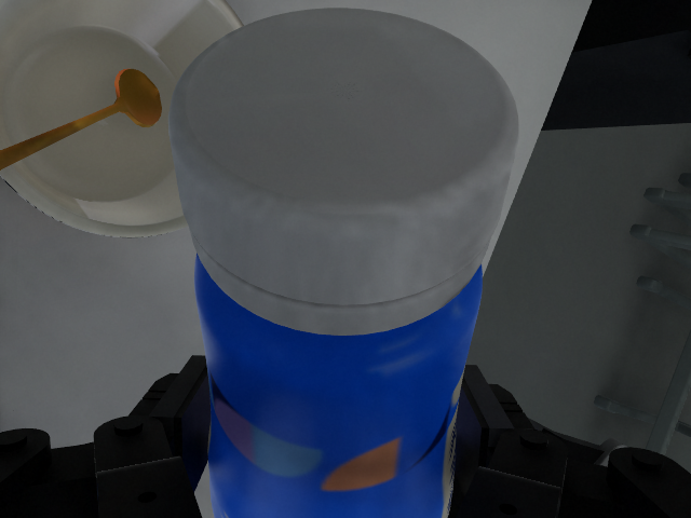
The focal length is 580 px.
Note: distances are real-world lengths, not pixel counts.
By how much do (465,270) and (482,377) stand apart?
0.079 metres

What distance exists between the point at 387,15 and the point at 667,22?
454mm

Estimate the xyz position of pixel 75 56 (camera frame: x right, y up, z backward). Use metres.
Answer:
(-0.110, 0.082, -0.236)

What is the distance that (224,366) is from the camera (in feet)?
0.275

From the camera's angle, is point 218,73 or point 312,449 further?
point 312,449

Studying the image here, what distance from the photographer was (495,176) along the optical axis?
0.059m

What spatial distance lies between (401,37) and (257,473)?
0.076 metres

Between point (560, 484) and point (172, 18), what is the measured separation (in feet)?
0.595

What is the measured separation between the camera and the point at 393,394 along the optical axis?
78 mm

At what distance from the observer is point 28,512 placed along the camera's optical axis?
9.8 centimetres

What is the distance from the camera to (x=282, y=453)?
92 millimetres

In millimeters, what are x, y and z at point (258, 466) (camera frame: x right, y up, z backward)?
(-15, -36, -101)

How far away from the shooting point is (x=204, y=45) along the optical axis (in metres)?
0.196

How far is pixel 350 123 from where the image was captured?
61 millimetres

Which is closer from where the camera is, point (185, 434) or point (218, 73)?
point (218, 73)

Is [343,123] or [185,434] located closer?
[343,123]

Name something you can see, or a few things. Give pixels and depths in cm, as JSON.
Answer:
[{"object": "gold spoon", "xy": [129, 99], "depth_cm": 23.1}]

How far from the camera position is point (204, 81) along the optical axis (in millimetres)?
65
